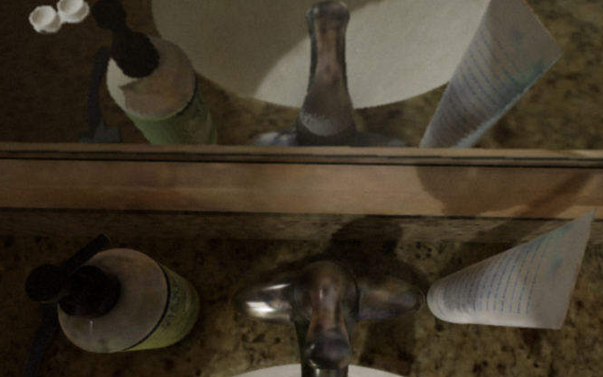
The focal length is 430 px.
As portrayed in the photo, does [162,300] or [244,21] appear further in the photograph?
[162,300]

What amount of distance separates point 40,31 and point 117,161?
11.6cm

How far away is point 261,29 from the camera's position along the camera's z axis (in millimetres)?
154

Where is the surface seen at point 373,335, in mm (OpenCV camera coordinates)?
(62, 124, 364)

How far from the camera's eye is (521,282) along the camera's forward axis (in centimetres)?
22.8

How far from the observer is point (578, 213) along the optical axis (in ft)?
0.98

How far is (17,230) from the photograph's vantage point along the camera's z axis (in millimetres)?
387

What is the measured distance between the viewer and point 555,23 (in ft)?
0.48

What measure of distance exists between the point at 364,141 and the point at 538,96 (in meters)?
0.09

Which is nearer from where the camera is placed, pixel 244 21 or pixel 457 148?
pixel 244 21

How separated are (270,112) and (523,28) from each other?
11.2cm

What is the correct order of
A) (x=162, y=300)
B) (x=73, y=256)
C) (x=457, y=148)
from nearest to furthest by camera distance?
(x=73, y=256), (x=457, y=148), (x=162, y=300)

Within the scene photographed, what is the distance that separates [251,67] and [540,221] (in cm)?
25.5

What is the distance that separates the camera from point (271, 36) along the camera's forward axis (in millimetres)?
158

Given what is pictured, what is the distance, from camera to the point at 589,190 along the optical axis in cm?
26.0

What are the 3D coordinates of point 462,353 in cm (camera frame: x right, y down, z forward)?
(13.4, 13.7, 35.7)

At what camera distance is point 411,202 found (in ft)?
0.95
